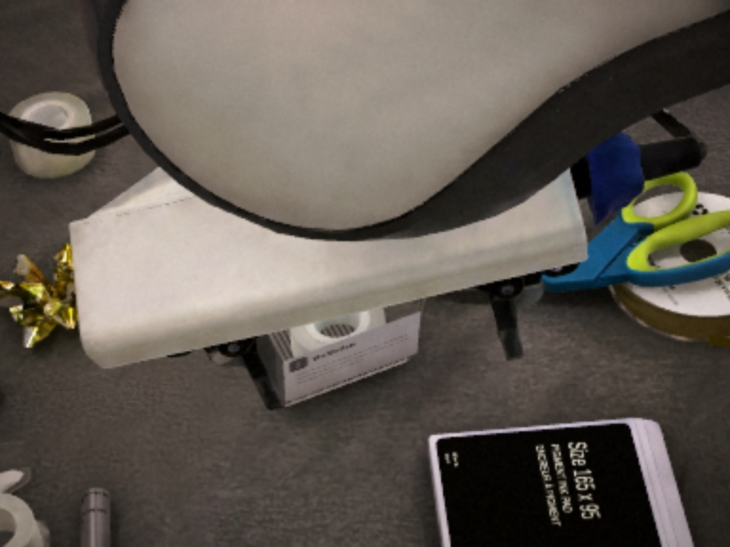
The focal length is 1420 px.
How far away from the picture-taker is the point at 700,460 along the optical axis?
2.400 ft

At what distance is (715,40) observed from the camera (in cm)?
20.8

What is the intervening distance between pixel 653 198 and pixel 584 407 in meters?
0.148

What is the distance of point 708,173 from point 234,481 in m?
0.357

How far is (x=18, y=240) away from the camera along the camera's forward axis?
861 millimetres

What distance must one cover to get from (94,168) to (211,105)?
682mm

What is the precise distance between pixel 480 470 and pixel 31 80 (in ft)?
1.468

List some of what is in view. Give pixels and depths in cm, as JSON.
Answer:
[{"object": "gold gift bow", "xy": [52, 306], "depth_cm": 78.3}]

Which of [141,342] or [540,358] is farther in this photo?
[540,358]

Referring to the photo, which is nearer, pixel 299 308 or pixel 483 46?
pixel 483 46

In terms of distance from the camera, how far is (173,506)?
0.723 metres

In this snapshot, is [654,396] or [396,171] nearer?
[396,171]

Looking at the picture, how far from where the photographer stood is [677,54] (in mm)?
211

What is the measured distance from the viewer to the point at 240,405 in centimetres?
76.6

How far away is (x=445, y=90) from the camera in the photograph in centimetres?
22.5

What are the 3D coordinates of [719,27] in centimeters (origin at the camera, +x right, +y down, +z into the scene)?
(5.2, -3.6, 20.7)

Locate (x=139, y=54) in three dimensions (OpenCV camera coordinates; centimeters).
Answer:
(-3.8, -3.7, 23.9)

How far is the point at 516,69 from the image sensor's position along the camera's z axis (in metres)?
0.221
